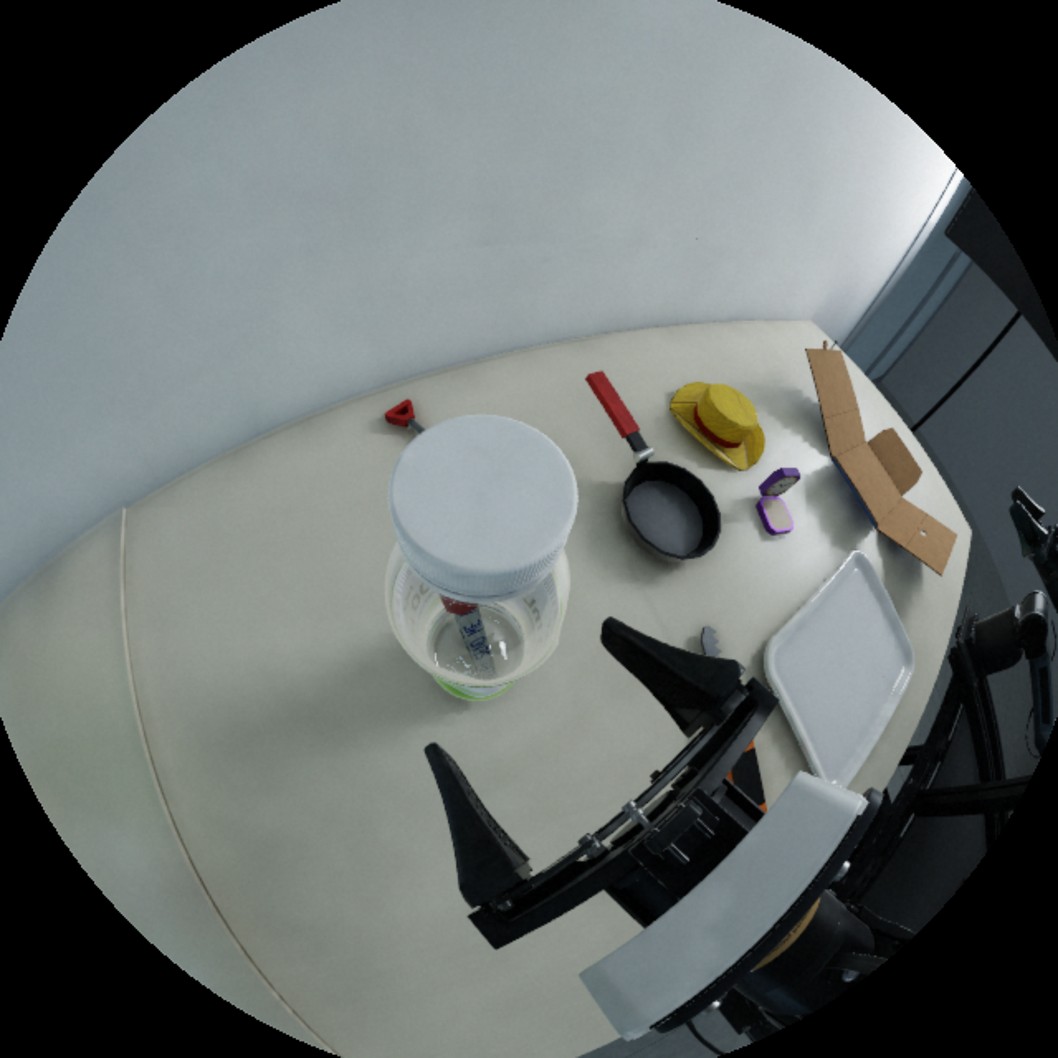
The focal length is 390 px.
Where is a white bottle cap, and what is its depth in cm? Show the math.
Location: (505, 496)
Edges: (388, 505), (576, 505)
Apparent size = 576 − 388 = 188 px
True size ≈ 3.7 cm
Distance from the camera = focal length × true size ÷ apparent size = 390 × 3.7 ÷ 188 = 7.7 cm
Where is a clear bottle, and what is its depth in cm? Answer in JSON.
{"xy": [465, 640], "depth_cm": 10.2}
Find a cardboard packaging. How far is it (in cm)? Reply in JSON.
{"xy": [875, 470], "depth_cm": 46.9}
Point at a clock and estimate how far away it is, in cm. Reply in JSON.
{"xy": [781, 523], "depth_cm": 36.5}
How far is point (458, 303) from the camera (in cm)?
34.0
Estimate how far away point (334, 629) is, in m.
0.266
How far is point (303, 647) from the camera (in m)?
0.255
